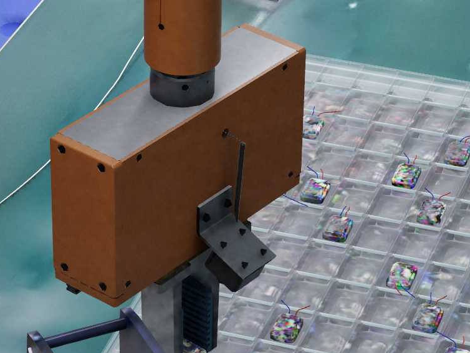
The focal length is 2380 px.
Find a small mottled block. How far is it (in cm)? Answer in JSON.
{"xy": [432, 217], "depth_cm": 147.1}
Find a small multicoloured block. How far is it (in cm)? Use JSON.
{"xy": [455, 156], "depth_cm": 153.0}
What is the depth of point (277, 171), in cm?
130.7
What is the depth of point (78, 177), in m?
1.202
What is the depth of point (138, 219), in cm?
121.5
